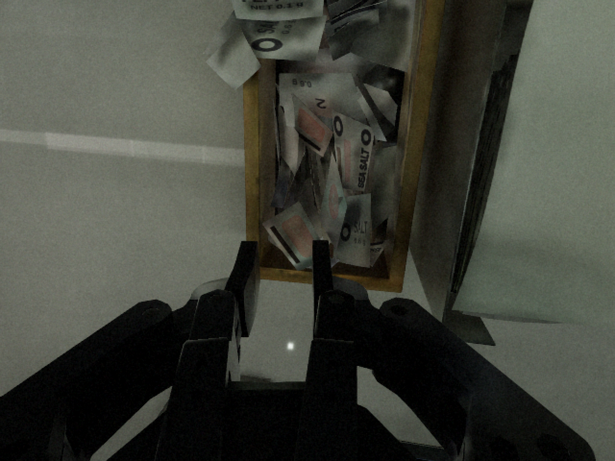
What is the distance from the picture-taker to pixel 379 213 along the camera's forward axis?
200 millimetres

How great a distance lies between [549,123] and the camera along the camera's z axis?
12.7cm

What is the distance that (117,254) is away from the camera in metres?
0.294

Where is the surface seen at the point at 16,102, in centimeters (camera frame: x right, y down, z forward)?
(-20.7, -9.1, 26.2)

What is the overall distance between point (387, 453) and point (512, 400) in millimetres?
32

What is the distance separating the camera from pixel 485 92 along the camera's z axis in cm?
12.0

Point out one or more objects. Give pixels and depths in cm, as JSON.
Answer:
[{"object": "wooden box", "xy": [405, 43], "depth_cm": 17.5}, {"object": "white packet", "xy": [267, 35], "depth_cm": 16.7}, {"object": "salt packet", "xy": [351, 168], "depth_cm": 19.3}]

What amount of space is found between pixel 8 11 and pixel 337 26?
0.746 ft

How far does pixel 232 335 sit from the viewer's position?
10.3cm

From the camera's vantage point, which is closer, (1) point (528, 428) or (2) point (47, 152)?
(1) point (528, 428)

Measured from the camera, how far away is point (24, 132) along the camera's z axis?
0.269 meters

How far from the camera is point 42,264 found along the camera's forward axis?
1.004 ft

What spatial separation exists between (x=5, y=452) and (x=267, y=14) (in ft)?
0.547

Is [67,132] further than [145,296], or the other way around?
[145,296]

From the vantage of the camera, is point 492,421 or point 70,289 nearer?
point 492,421

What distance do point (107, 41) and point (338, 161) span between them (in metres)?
0.178

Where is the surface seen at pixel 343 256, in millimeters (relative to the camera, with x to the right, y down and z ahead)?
(20, 15, 206)

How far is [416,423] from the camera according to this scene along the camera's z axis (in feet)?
1.021
